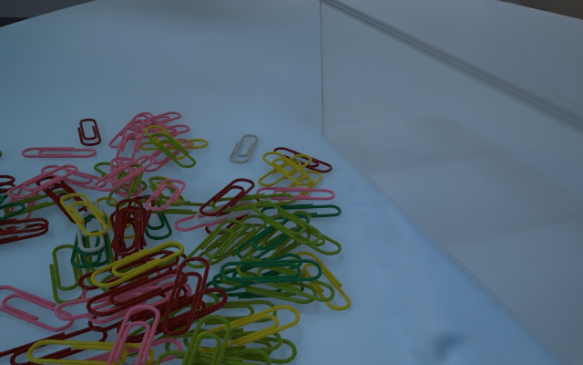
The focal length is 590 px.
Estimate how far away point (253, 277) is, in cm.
15.9
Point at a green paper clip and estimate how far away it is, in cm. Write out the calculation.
Position in the image: (263, 265)
Opposite edges: (220, 273), (322, 269)
Apparent span = √((322 - 220)² + (273 - 269)²) = 102 px
Real span ≈ 2.8 cm
Depth = focal length · real span / apparent span = 590 · 2.8 / 102 = 16.2 cm
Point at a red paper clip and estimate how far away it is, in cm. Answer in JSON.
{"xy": [190, 259], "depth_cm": 16.2}
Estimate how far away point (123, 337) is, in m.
0.14
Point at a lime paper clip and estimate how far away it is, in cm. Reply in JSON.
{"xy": [194, 350], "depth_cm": 13.3}
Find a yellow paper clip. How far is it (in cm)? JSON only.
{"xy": [254, 318], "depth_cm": 15.0}
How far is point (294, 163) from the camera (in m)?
0.23
